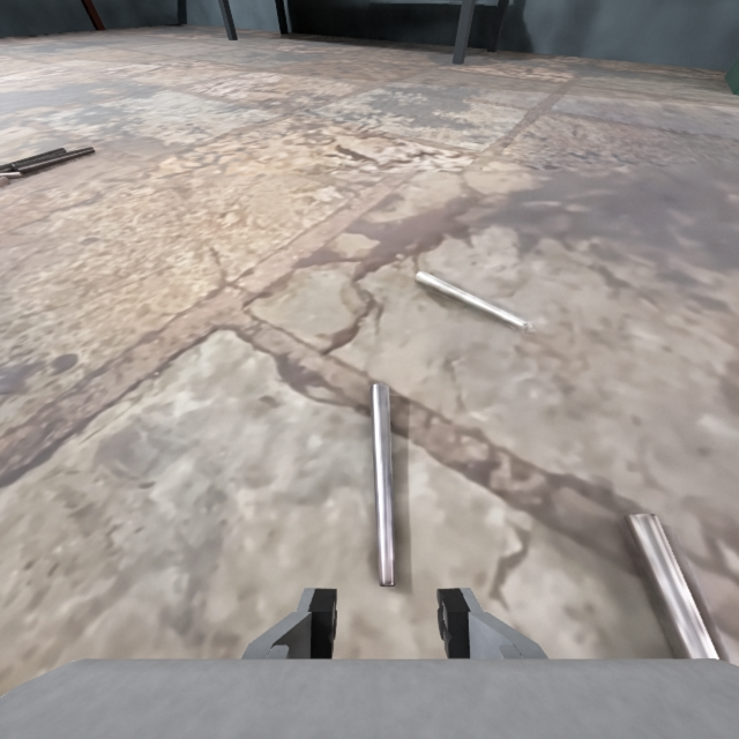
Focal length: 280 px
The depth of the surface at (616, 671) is 7.3cm.
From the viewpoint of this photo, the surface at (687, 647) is 16.5cm away.
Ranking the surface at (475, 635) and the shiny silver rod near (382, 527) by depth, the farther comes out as the shiny silver rod near (382, 527).
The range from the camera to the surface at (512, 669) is 7.4cm.
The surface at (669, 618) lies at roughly 17.5cm from the camera.
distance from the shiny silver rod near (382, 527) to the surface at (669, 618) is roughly 18.7cm
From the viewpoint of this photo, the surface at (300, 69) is 129.8cm away.
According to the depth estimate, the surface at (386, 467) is 22.3cm from the camera.
